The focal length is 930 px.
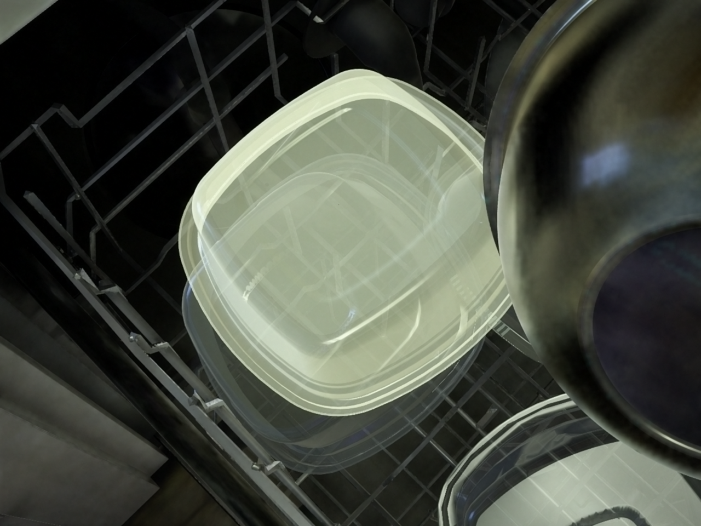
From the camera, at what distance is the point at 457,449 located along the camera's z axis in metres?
0.967

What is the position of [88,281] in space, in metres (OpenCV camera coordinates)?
(-0.125, 0.009, 0.445)

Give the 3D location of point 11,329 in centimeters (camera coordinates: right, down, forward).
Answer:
(-20.2, 3.9, 55.3)

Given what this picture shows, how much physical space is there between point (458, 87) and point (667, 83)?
88.6cm

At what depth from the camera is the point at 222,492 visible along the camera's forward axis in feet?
1.585

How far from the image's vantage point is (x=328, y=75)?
3.569 ft

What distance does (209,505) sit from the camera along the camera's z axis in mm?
1098

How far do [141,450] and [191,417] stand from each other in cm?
6.0

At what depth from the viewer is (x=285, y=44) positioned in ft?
3.683

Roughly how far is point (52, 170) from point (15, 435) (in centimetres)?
56.1

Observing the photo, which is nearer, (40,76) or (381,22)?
(381,22)

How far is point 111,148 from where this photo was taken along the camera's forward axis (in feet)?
3.533

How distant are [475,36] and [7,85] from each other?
1.831 ft

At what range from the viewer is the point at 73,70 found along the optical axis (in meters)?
1.120

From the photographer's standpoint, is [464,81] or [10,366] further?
[464,81]

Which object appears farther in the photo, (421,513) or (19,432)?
(421,513)

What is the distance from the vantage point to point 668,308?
0.255 m
